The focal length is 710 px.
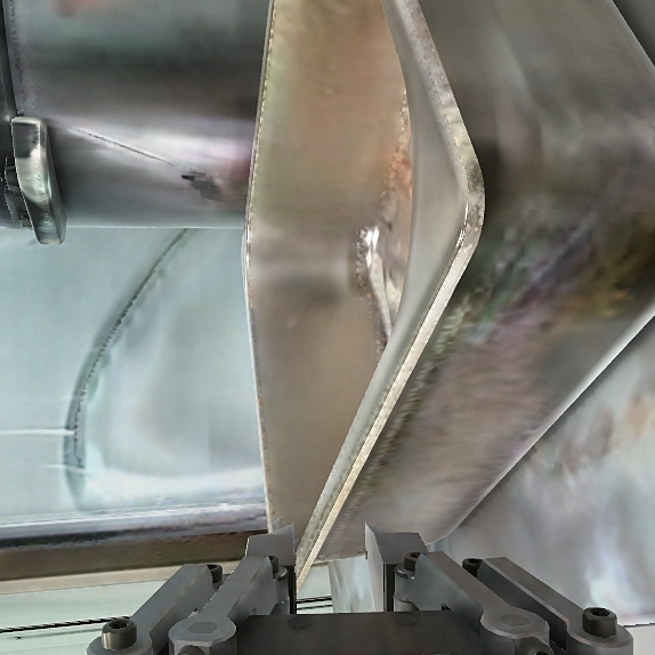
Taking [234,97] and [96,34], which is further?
[234,97]

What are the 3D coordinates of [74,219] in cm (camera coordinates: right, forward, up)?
(-22.4, 62.6, 9.5)

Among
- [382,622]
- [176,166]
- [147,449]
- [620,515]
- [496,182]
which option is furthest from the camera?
[147,449]

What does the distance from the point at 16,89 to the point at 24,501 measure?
39.9cm

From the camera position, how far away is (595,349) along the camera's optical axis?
0.220m

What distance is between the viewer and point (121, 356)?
0.777 m

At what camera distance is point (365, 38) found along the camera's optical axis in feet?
1.262

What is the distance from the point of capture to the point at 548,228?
0.595 feet

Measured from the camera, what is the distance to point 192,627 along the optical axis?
116 mm

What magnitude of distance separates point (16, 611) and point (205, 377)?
0.355 metres

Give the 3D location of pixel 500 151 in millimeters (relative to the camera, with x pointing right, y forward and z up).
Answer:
(43, 176, 44)

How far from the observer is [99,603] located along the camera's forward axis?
2.732ft

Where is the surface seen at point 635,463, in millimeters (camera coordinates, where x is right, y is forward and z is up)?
(103, 238, -46)

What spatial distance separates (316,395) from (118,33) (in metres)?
0.284

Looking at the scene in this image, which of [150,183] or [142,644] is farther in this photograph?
[150,183]

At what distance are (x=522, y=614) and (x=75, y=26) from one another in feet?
1.596

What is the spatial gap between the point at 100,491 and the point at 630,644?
2.202 ft

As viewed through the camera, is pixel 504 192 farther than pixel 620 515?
No

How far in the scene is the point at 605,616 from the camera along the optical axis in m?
0.112

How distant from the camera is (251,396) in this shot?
786 millimetres

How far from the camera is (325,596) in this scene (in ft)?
3.716

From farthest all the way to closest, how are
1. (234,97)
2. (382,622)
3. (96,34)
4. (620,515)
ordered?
(234,97), (96,34), (620,515), (382,622)

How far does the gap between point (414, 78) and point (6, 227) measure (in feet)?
1.838
